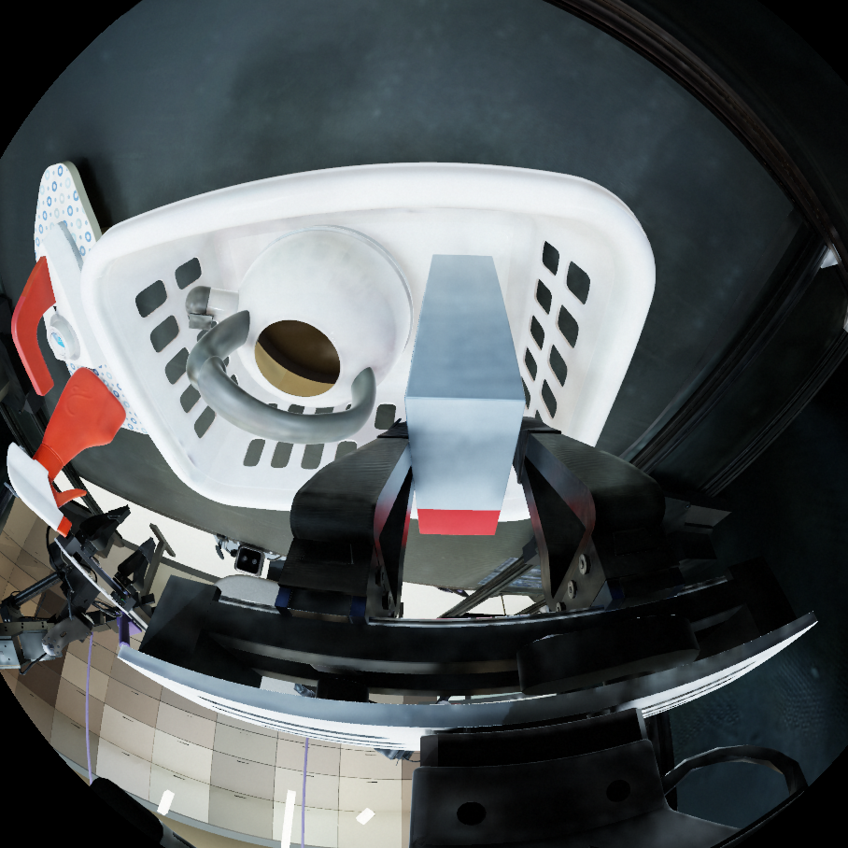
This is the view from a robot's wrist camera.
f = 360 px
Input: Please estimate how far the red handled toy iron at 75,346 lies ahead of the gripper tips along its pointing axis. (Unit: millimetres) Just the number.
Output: 60
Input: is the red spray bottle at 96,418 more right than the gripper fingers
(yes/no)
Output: No
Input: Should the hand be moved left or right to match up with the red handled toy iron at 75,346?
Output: left
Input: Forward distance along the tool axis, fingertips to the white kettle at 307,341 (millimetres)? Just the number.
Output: 120
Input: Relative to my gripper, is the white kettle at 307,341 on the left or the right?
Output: left
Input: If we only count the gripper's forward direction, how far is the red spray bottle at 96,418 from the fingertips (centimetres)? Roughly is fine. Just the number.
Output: 6
